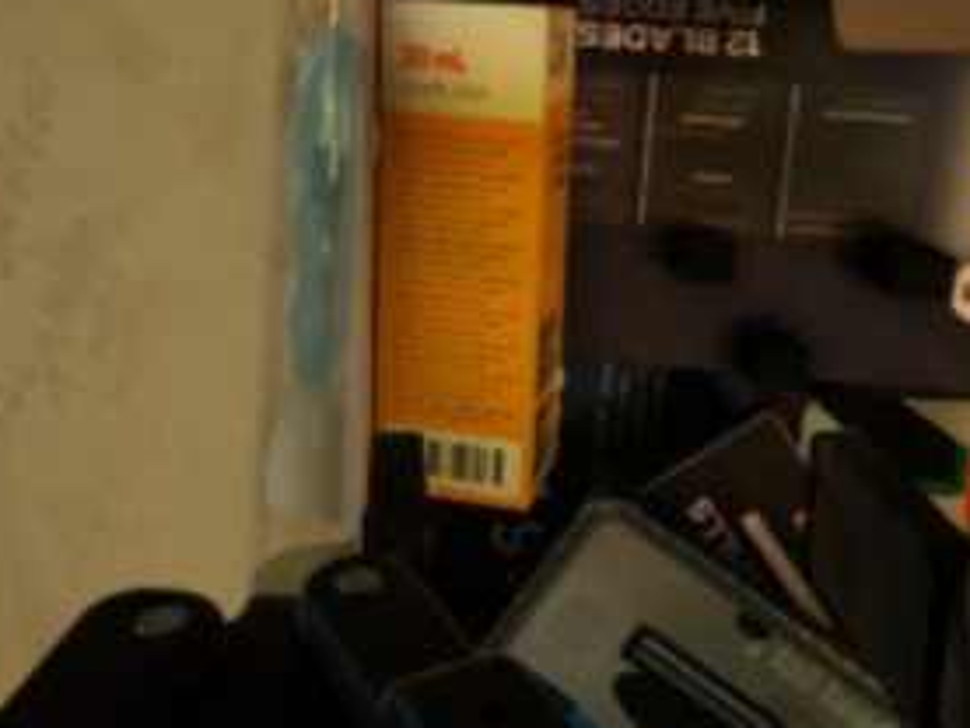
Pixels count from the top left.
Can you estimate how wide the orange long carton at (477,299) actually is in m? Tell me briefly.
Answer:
Around 0.052 m, I'd say.
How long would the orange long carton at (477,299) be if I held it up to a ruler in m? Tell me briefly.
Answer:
Roughly 0.132 m.
